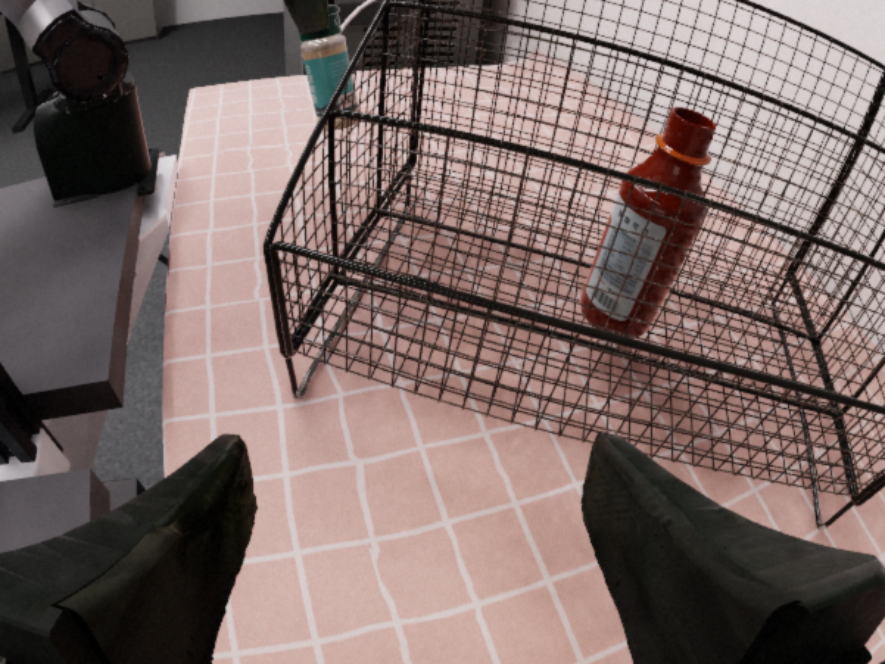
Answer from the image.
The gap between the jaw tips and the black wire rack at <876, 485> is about 281 mm.
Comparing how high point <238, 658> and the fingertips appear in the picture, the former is lower.
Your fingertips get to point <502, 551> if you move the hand 44 mm to the right, 127 mm down and 100 mm forward.
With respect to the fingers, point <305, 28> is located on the left.
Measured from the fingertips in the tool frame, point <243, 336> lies 116 mm to the left, 57 mm down and 222 mm forward.
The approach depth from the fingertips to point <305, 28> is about 301 mm.
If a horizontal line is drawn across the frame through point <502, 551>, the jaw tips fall above it.
